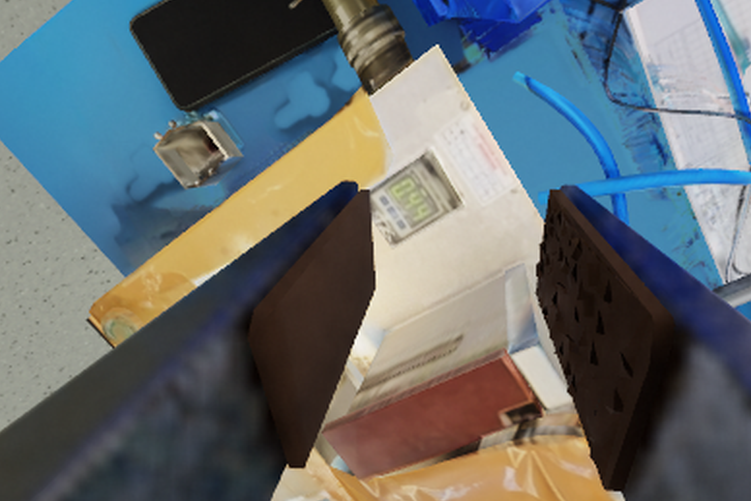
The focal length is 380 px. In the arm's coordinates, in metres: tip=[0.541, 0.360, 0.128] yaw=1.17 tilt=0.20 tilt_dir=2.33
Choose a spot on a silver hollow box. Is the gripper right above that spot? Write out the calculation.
Silver hollow box: at (196, 151)
Going straight down, the gripper lands at: (440, 193)
Offset right in the picture ≈ -0.213 m
Offset up in the picture ≈ 0.018 m
Picture right, in the arm's axes = (cos(yaw), sin(yaw)) = (cos(1.17), sin(1.17)) = (0.390, 0.921)
Picture up, in the arm's axes = (-sin(yaw), cos(yaw)) = (-0.921, 0.390)
Move = offset right * picture right + offset up * picture up = -0.213 * (0.390, 0.921) + 0.018 * (-0.921, 0.390) = (-0.100, -0.189) m
Target = tip + move = (0.541, 0.360) + (-0.100, -0.189) = (0.441, 0.171) m
Distance to move = sqrt((-0.100)^2 + (-0.189)^2) = 0.214 m
Lined up (within 0.02 m)? 0.214 >= 0.02, so no
